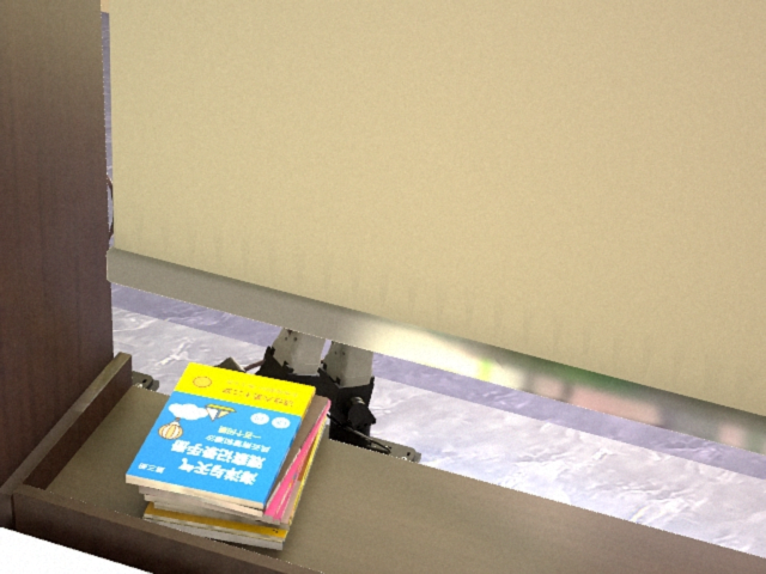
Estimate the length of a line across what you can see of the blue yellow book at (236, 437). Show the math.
True span ~ 16.7 cm
Edges: (155, 421), (289, 448)
Apparent span = sqrt((289 - 155)**2 + (448 - 421)**2) = 137 px
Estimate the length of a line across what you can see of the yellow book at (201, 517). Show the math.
True span ~ 16.9 cm
Edges: (146, 508), (286, 533)
Apparent span = sqrt((286 - 146)**2 + (533 - 508)**2) = 142 px
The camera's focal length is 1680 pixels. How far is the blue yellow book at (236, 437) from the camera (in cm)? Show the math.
Distance from the camera = focal length * true span / apparent span = 1680 * 16.7 / 137 = 204.8 cm
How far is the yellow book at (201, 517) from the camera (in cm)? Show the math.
Distance from the camera = focal length * true span / apparent span = 1680 * 16.9 / 142 = 199.9 cm
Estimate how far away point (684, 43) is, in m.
1.29
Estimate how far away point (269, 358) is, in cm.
239.9
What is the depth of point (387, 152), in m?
1.43
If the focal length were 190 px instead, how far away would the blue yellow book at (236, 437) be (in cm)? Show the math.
Distance from the camera = focal length * true span / apparent span = 190 * 16.7 / 137 = 23.2 cm
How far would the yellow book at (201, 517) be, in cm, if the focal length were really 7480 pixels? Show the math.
Distance from the camera = focal length * true span / apparent span = 7480 * 16.9 / 142 = 890.2 cm
